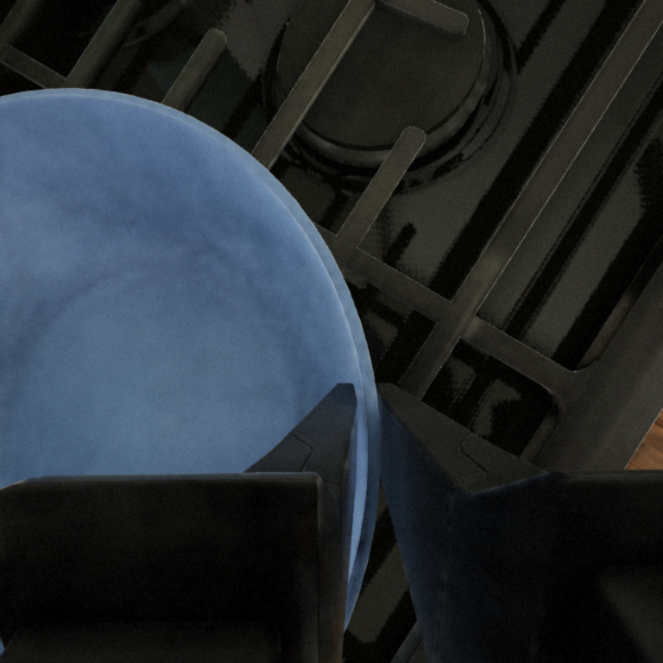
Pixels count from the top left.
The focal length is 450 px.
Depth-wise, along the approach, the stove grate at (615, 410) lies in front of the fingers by 38mm.
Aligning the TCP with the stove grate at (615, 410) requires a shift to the right.
